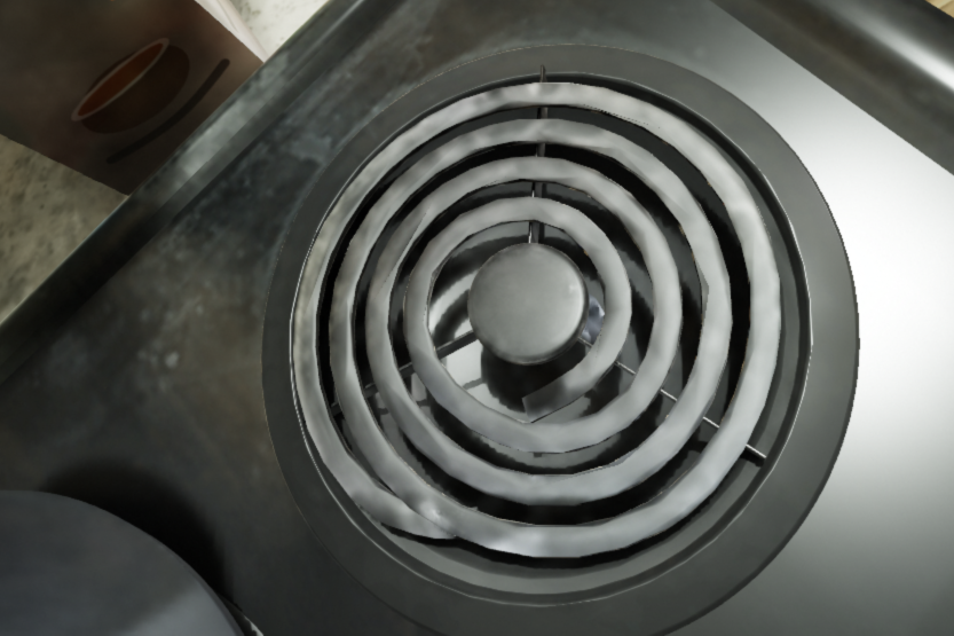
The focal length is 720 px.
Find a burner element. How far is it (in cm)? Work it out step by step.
Location: (511, 289)
Endpoints: (300, 285), (779, 337)
Apparent span = √((779 - 300)² + (337 - 285)²) = 482 px
Physical span ≈ 14.7 cm
Distance from the camera = focal length · physical span / apparent span = 720 · 14.7 / 482 = 22.0 cm
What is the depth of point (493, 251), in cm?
27.3
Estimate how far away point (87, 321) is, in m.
0.269
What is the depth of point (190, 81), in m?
0.300
